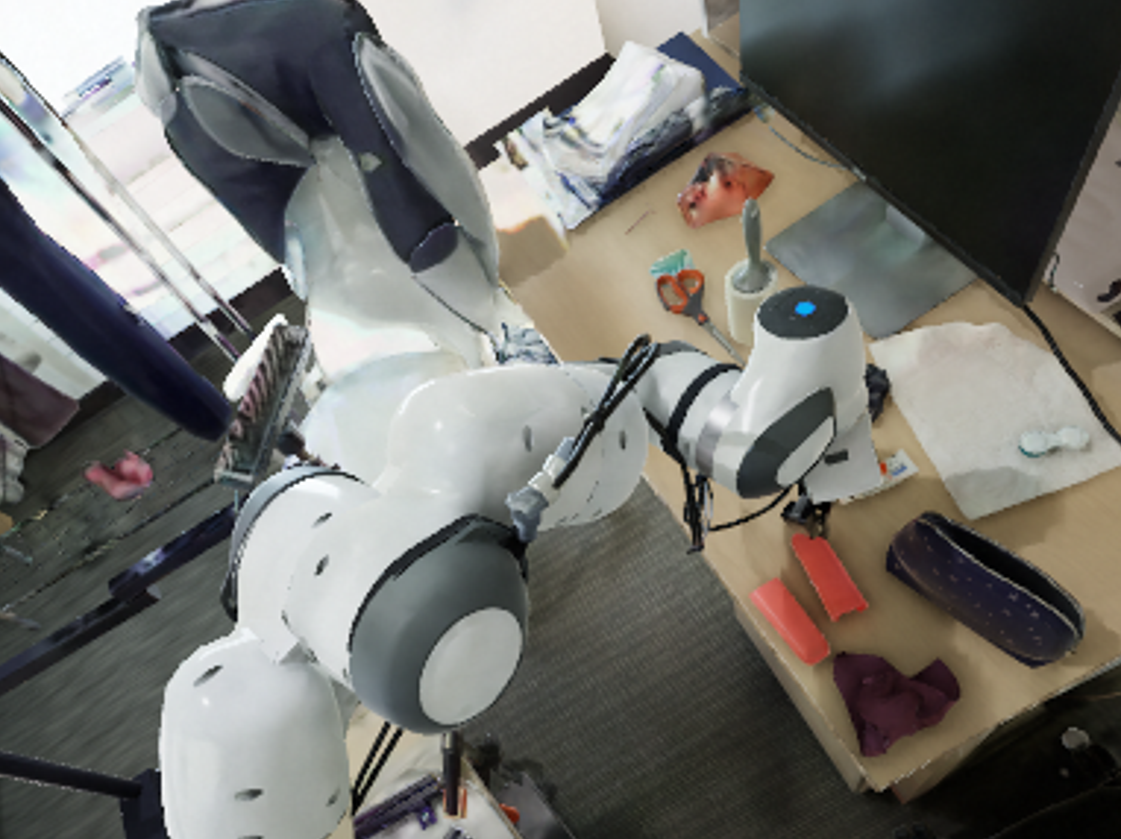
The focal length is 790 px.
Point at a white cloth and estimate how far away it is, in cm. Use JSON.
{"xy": [981, 418], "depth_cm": 97.4}
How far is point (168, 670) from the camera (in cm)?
221.5
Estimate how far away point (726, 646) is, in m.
1.713
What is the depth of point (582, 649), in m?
1.822
